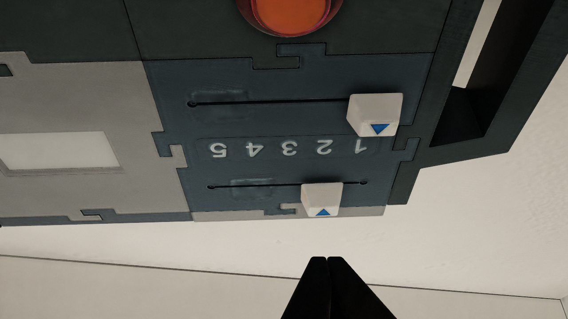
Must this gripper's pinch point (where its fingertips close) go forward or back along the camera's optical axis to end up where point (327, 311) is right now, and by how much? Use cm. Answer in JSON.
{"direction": "back", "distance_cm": 2.9}

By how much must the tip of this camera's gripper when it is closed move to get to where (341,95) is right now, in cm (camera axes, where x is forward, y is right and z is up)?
(5.0, 1.0, 5.3)

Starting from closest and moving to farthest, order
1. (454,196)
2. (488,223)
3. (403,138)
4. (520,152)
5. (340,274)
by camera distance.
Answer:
(340,274), (403,138), (520,152), (454,196), (488,223)

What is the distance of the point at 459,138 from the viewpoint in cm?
20.4

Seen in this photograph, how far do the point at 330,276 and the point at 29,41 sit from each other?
0.398ft

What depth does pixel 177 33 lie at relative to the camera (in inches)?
6.02

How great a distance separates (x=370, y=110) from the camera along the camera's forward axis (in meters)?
0.169

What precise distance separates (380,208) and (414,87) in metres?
0.085

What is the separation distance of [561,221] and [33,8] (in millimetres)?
461

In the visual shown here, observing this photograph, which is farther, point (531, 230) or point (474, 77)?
point (531, 230)

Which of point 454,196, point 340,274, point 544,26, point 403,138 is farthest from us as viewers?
point 454,196

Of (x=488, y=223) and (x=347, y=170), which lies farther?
(x=488, y=223)

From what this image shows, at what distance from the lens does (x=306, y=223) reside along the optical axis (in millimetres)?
430

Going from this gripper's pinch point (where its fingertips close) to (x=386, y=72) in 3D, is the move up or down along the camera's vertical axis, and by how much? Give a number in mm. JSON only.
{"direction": "up", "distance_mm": 60}

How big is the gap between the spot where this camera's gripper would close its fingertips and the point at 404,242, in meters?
0.360

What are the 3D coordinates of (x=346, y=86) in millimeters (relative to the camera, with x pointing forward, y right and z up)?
(174, 23, 27)

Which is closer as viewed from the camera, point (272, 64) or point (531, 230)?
point (272, 64)

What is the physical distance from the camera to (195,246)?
460 mm

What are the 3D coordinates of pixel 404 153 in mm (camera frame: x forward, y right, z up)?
(207, 53, 3)

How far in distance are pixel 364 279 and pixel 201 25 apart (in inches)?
17.45

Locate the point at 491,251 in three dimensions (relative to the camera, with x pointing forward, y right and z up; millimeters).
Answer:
(491, 215, -96)

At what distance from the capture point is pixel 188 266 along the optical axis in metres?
0.498

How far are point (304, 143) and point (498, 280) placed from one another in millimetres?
453

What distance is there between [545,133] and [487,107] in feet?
0.572

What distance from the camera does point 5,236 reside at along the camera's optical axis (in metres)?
0.433

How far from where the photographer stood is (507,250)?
19.24 inches

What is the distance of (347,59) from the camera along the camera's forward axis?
0.538 feet
